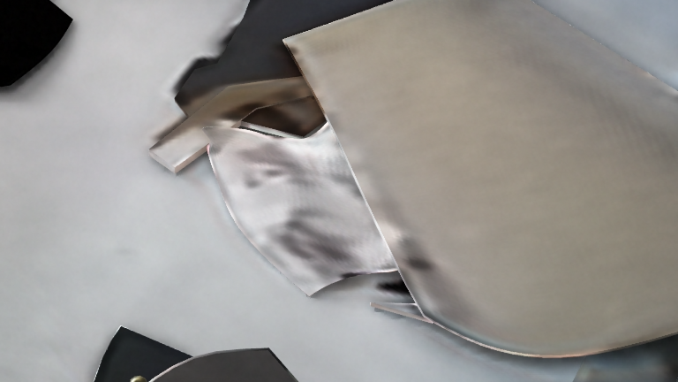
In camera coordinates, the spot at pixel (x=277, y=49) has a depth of 1.163m.
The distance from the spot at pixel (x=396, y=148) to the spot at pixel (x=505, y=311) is 0.183m.
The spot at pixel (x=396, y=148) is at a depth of 1.094m.
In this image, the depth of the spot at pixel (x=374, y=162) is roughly 1.083m.
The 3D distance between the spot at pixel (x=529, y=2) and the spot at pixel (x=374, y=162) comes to 0.268m.
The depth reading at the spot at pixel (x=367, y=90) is 1.130m.
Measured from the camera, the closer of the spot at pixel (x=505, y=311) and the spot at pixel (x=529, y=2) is the spot at pixel (x=505, y=311).
